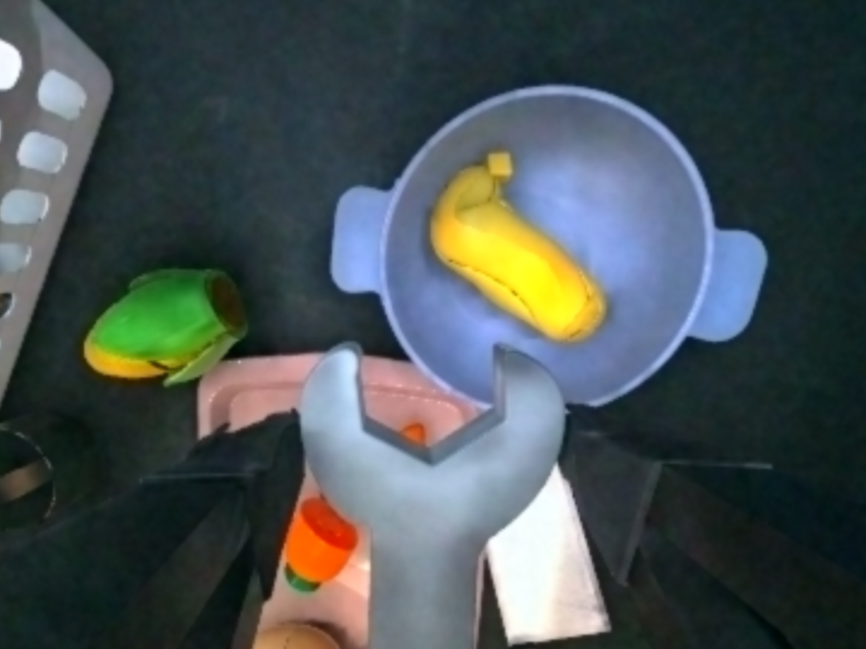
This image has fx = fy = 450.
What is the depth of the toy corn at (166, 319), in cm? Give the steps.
True size ~ 5.5 cm
Edges: (93, 346), (211, 303)
Size in pixels = sqrt((211 - 93)**2 + (346 - 303)**2) = 126 px
Depth = focal length * true size / size in pixels = 450 * 5.5 / 126 = 19.6 cm
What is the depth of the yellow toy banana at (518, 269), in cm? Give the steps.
True size ~ 8.4 cm
Edges: (454, 178), (568, 340)
Size in pixels = sqrt((568 - 454)**2 + (340 - 178)**2) = 198 px
Depth = focal length * true size / size in pixels = 450 * 8.4 / 198 = 19.1 cm
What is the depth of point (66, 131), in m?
0.20
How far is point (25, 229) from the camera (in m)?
0.20
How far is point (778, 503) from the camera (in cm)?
4.6
